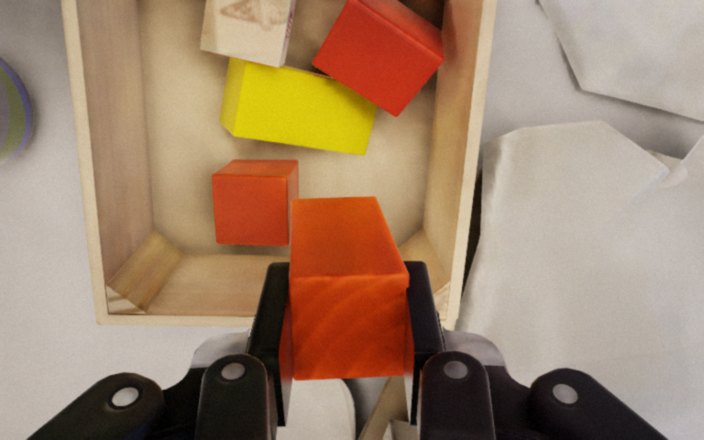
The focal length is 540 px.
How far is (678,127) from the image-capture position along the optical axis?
0.245 m

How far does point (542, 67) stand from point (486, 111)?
0.097 feet

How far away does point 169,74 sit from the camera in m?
0.224

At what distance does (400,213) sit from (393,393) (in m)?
0.081

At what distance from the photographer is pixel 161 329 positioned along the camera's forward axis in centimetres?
26.6

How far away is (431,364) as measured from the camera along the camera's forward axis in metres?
0.102

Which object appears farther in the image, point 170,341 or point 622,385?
point 170,341

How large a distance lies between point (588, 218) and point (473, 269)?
0.046m

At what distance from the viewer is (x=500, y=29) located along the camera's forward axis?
22.7 cm

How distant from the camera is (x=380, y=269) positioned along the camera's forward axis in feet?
0.423

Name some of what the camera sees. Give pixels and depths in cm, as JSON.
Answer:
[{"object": "red block", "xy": [346, 295], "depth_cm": 12.7}]

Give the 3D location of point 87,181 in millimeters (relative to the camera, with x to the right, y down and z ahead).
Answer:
(-87, -13, 178)

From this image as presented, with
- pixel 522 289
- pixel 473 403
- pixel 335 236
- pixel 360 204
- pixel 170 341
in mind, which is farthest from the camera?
pixel 170 341

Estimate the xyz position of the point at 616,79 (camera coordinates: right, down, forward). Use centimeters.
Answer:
(11.3, -6.0, 23.0)

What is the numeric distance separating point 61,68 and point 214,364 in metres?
0.179

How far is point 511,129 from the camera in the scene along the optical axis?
0.241m

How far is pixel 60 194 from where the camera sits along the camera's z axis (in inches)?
9.52

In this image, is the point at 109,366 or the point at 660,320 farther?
the point at 109,366
